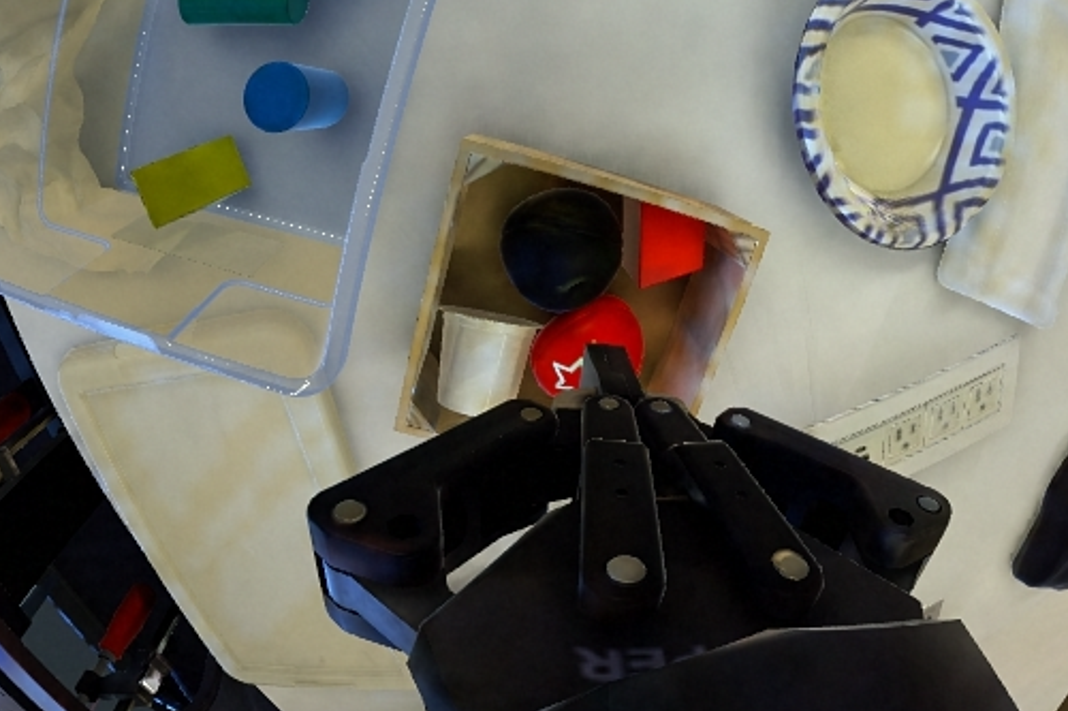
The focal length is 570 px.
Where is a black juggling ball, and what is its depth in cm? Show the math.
Pixel: (567, 227)
Opposite edges: (536, 194), (590, 303)
Size in the image = √((590 − 536)² + (303 − 194)²) = 122 px
Physical size ≈ 5.2 cm
Depth = focal length × physical size ÷ size in the image = 570 × 5.2 ÷ 122 = 24.3 cm
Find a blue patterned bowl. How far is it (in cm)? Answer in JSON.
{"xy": [906, 139], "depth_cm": 25.9}
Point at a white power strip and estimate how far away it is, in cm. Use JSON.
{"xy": [883, 425], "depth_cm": 32.6}
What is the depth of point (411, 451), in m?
0.10
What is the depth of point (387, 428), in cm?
32.3
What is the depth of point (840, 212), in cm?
24.1
